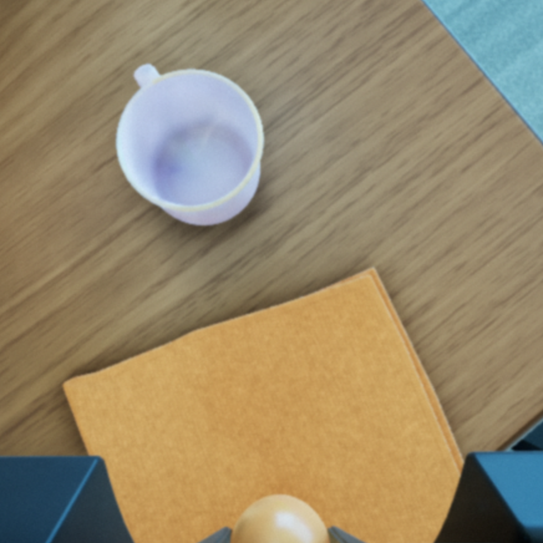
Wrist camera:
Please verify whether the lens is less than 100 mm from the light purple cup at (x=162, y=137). no
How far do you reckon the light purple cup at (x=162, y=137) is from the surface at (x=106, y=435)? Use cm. 12.9 cm
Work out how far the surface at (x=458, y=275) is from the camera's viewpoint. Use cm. 20.1 cm
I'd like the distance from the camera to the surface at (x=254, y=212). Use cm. 20.3 cm
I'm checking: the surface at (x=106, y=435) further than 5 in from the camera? yes
